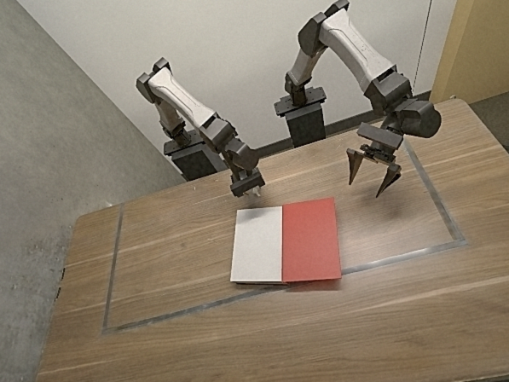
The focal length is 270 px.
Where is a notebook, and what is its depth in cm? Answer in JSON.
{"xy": [260, 260], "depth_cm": 76.0}
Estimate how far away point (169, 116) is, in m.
0.924
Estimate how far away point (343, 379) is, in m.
0.606
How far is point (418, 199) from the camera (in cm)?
75.3
